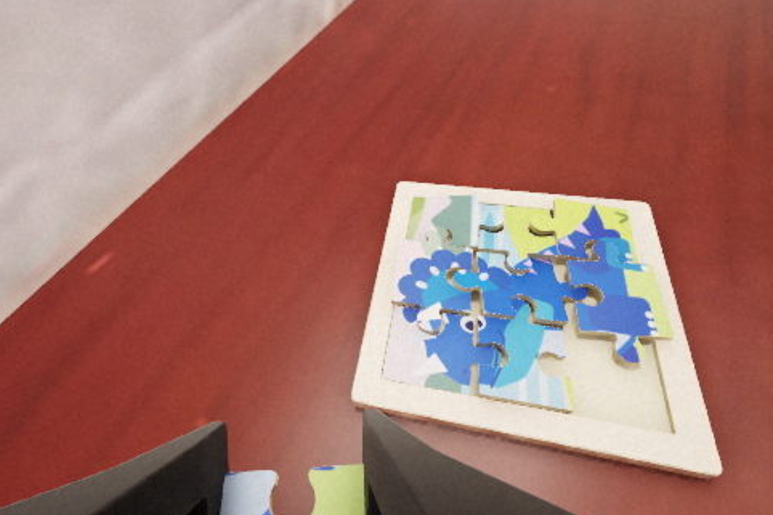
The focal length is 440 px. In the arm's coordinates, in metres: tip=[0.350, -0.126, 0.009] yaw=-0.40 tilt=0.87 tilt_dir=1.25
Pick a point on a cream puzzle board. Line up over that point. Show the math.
Cream puzzle board: pixel (664, 397)
Where the gripper would land: (328, 497)
Offset right in the picture ≈ 0.108 m
Offset up in the picture ≈ 0.025 m
Picture right, in the arm's axes = (cos(yaw), sin(yaw)) = (cos(-0.40), sin(-0.40)) = (0.921, -0.389)
Picture up, in the arm's axes = (-sin(yaw), cos(yaw)) = (0.389, 0.921)
Move = offset right * picture right + offset up * picture up = 0.108 * (0.921, -0.389) + 0.025 * (0.389, 0.921) = (0.109, -0.019) m
Goal = tip + move = (0.350, -0.126) + (0.109, -0.019) = (0.459, -0.145) m
Distance to move = sqrt(0.109^2 + (-0.019)^2) = 0.111 m
Already lined up (within 0.02 m)? 0.111 >= 0.02, so no
